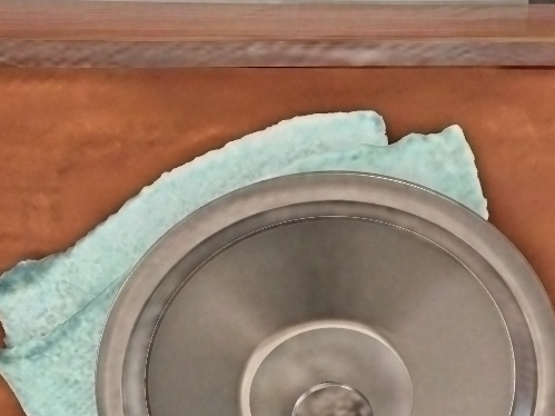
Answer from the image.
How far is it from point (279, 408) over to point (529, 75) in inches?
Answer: 3.4
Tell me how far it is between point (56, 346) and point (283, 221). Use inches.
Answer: 2.2
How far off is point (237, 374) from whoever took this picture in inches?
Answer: 7.6
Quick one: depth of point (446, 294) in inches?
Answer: 7.5
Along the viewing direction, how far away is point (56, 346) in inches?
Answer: 7.7
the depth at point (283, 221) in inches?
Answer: 7.3
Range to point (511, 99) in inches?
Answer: 7.3
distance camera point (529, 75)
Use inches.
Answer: 7.2
